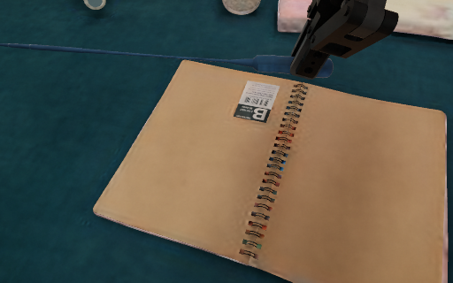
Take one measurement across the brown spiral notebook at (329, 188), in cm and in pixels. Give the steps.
Physical size ≈ 29.7 cm
Edges: (130, 148), (447, 213)
Size in the image = √((447 - 130)² + (213 - 148)²) = 324 px
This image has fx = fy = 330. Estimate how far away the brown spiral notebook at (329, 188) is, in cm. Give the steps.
Distance from the camera = focal length · physical size / size in the image = 330 · 29.7 / 324 = 30.2 cm
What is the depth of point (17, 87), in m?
0.411
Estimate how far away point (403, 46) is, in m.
0.410
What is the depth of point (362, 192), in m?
0.297
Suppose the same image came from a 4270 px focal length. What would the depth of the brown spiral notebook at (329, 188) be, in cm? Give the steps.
Distance from the camera = focal length · physical size / size in the image = 4270 · 29.7 / 324 = 391.4 cm
